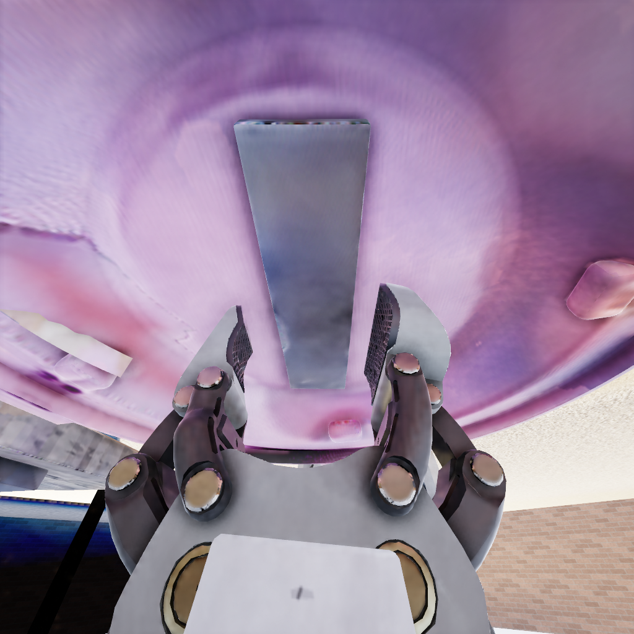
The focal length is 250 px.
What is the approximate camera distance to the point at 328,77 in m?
0.074

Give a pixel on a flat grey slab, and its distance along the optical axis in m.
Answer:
(317, 256), 0.109 m

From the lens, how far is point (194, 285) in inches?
5.07

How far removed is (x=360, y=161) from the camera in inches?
3.28

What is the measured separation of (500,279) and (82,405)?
24.3 cm

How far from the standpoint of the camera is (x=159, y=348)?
0.523ft

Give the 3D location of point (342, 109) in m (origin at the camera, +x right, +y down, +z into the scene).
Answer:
(0.008, -0.065, 0.080)

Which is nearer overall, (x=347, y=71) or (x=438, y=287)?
(x=347, y=71)

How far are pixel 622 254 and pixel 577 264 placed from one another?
1.2 centimetres

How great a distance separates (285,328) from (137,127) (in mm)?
99

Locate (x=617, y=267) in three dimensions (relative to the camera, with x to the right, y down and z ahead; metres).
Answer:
(0.110, -0.018, 0.093)

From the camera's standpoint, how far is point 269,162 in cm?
8.3

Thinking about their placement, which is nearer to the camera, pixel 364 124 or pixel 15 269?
pixel 364 124

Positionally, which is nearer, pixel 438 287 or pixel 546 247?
pixel 546 247

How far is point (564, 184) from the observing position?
0.087m

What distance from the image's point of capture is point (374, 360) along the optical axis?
0.117 metres

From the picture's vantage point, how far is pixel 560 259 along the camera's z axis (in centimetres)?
10.6
